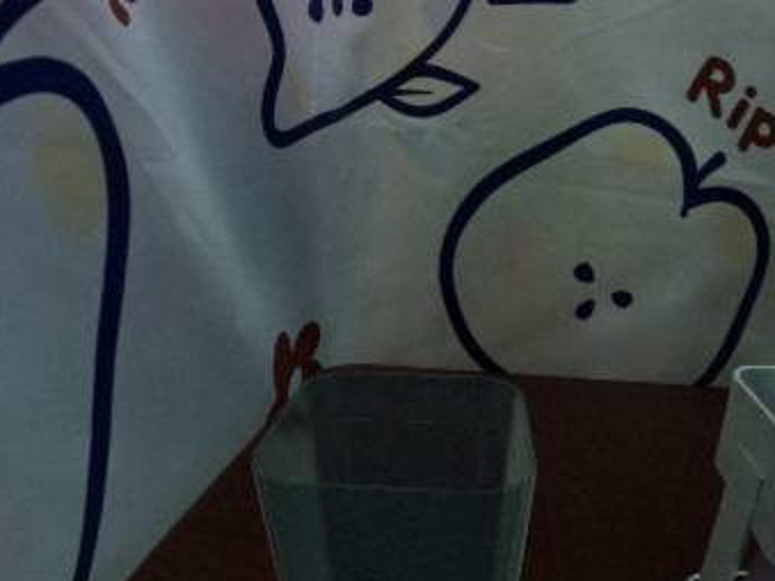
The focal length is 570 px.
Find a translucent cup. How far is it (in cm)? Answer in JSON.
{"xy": [435, 492], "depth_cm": 13.2}
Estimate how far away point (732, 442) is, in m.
0.171
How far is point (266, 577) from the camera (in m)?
0.238
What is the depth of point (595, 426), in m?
0.388
